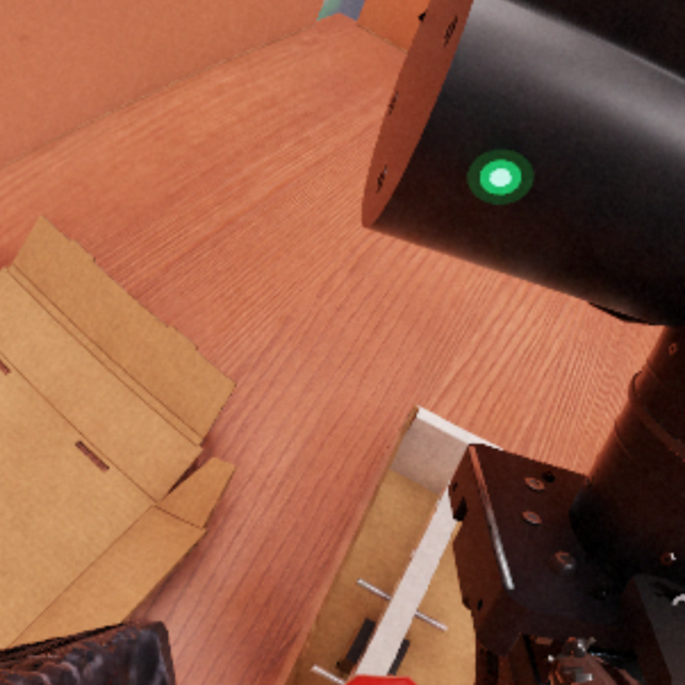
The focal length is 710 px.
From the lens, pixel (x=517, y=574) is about 5.0 inches away.
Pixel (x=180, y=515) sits 14.7 inches from the camera.
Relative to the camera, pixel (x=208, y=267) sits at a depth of 20.4 inches.
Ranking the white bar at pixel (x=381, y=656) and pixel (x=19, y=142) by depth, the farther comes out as pixel (x=19, y=142).
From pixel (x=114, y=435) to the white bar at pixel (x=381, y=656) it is 7.5 inches.
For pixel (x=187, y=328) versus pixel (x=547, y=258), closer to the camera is pixel (x=547, y=258).
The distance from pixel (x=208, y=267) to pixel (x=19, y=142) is 7.3 inches.
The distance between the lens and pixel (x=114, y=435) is 15.6 inches.
